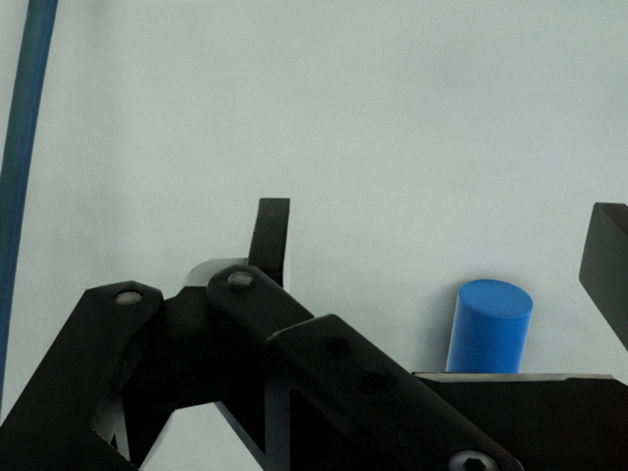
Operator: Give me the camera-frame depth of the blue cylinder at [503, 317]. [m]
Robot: Close to 0.266 m.
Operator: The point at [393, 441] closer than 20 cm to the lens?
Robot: yes
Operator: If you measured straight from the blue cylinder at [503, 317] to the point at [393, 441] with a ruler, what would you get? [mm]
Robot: About 196 mm apart.
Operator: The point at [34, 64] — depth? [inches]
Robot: Its depth is about 8.2 in.
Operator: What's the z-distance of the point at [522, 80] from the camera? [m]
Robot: Roughly 0.256 m.
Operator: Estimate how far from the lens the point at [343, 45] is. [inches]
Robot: Roughly 9.8 in from the viewpoint.
